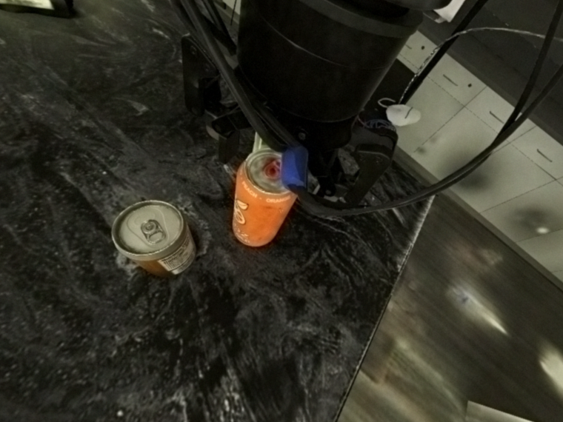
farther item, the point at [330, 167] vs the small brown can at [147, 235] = The small brown can at [147, 235].
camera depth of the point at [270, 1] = 7.3 cm.
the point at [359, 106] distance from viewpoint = 10.6 cm.
